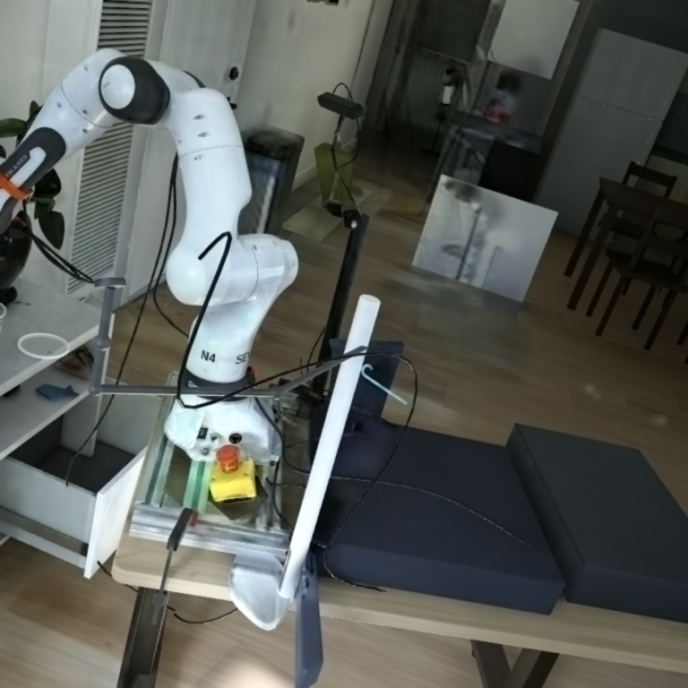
How far back from the lens is the surface at (294, 591)?
A. 2.22 meters
B. 1.20 meters

B. 1.20 meters

How much further from the lens than the surface at (383, 680) is the surface at (109, 276)?
A. 2.59 meters
B. 1.25 meters
C. 0.87 meters
D. 1.80 meters

C. 0.87 meters

The surface at (352, 388) — depth?
A. 0.56 meters
B. 1.05 meters

B. 1.05 meters

What distance separates the surface at (159, 446) from the camera?
A. 2.62 meters
B. 9.04 meters
C. 1.41 meters
D. 4.87 meters

C. 1.41 meters

depth check: the surface at (354, 388) vs the surface at (386, 496), which is farther
A. the surface at (386, 496)
B. the surface at (354, 388)

A. the surface at (386, 496)

